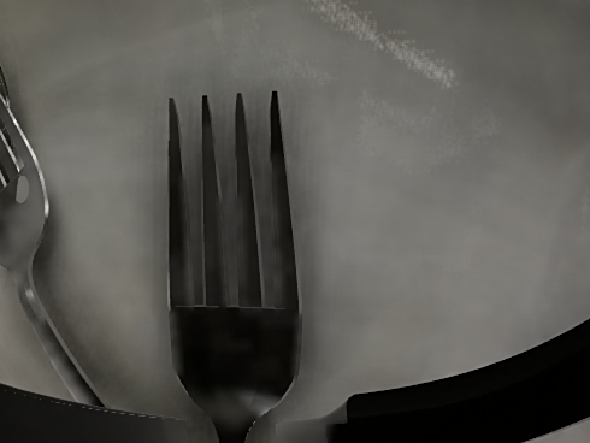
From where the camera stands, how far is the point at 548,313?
0.079 meters

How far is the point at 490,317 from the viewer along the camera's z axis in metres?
0.081

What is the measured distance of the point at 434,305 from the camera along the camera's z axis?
0.081m

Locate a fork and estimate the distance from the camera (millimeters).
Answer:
(258, 338), 78 millimeters

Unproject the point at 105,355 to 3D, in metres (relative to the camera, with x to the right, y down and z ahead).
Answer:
(-0.050, 0.035, 0.082)

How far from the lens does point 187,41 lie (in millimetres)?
78

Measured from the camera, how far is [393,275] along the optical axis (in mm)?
80

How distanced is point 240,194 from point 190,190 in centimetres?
1.5

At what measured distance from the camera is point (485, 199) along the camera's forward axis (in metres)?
0.080

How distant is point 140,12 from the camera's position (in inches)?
3.04

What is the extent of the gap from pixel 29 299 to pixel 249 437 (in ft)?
0.218

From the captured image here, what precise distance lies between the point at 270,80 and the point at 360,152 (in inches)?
1.04

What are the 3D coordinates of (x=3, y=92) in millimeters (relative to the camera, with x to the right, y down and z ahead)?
(-96, -44, 87)

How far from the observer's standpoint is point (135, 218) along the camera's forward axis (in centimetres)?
8.1

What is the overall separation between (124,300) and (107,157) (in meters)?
0.036
